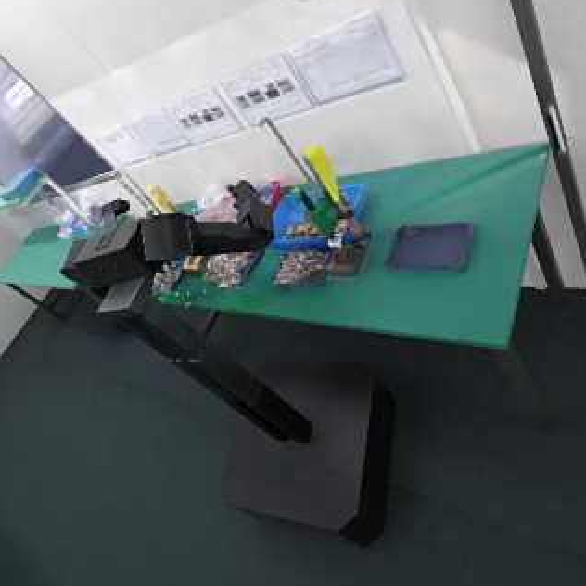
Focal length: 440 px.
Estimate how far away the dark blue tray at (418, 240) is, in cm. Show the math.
Real size: about 21.7 cm
Opposite edges: (389, 246), (468, 246)
Apparent size = 468 - 389 = 79 px
Depth = focal length * real size / apparent size = 440 * 21.7 / 79 = 120.9 cm
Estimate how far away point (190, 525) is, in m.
2.04
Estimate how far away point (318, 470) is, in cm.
158.6
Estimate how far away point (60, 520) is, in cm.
260.0
